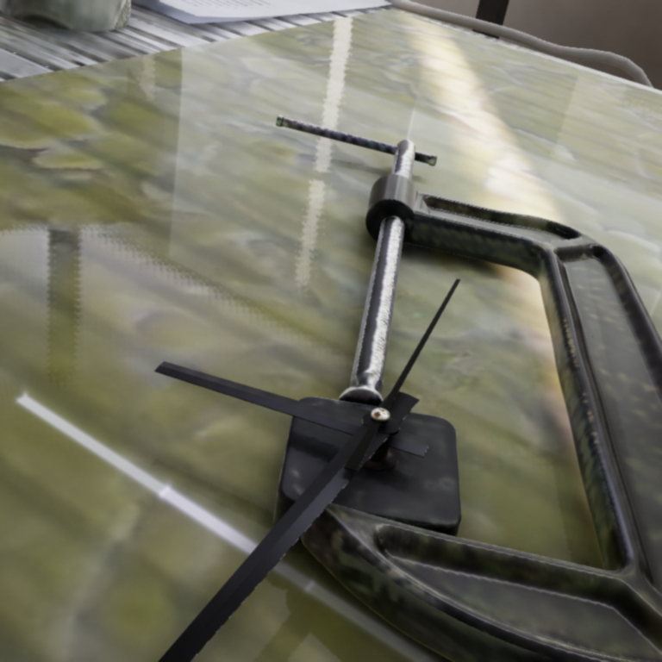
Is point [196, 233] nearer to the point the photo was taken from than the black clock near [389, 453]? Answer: No
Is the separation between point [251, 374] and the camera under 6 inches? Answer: No
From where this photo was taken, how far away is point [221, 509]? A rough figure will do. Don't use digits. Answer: Eleven inches
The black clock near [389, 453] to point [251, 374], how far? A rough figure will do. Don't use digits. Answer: Three inches
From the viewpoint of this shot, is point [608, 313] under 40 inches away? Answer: Yes
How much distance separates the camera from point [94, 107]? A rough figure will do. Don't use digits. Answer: Twenty-one inches
